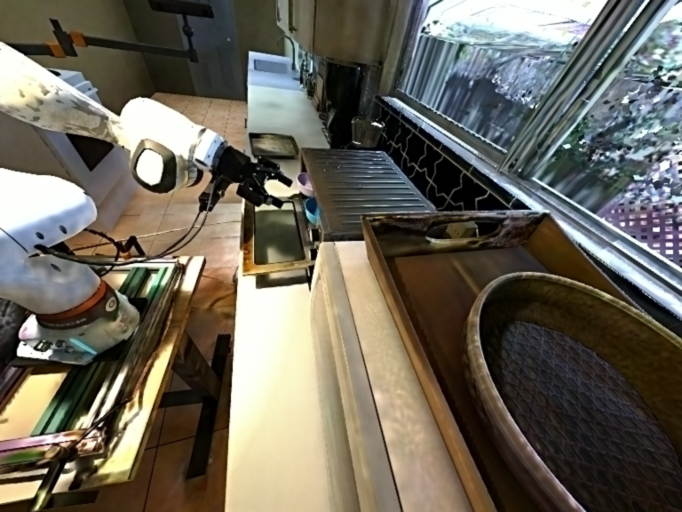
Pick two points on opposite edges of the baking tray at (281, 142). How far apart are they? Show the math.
True size ≈ 26.2 cm
Edge pixels: (250, 145), (298, 146)
Apparent size = √((298 − 250)² + (146 − 145)²) = 48 px
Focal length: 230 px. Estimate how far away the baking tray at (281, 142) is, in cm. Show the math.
Depth = focal length × true size / apparent size = 230 × 26.2 / 48 = 125.5 cm
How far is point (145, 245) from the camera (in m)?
1.82
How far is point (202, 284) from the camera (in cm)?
165.7
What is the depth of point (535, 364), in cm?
25.5
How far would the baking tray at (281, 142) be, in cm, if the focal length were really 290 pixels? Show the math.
Depth = focal length × true size / apparent size = 290 × 26.2 / 48 = 158.3 cm
